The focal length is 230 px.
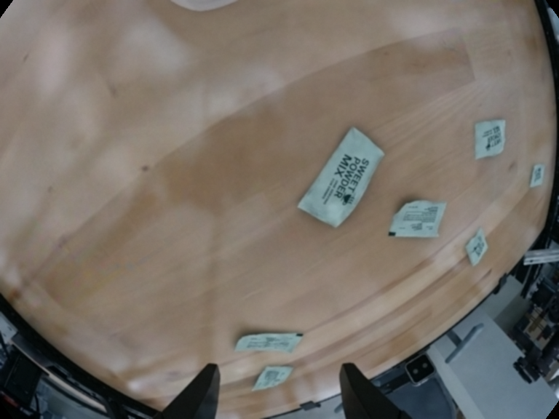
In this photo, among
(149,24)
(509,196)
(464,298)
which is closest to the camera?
(149,24)

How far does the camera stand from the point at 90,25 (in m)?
0.074

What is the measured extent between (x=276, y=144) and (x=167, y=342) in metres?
0.202

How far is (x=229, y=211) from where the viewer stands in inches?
5.48

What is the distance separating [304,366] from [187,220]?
0.222m

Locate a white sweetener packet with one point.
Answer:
(355, 172)

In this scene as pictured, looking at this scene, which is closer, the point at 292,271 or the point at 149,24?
the point at 149,24

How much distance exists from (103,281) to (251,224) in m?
0.131

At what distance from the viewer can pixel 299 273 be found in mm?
168

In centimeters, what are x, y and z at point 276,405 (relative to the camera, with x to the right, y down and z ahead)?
(-0.4, 31.5, 28.2)

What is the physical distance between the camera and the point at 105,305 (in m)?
0.152

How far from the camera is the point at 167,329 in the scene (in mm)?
172

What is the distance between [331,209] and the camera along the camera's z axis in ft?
0.479

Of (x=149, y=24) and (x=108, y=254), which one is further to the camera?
(x=108, y=254)

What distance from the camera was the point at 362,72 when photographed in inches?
4.63

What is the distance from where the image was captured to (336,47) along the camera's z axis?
4.32 inches

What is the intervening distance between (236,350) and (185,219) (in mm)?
140

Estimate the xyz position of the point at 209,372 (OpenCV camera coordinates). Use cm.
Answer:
(-2.7, 6.4, 7.3)
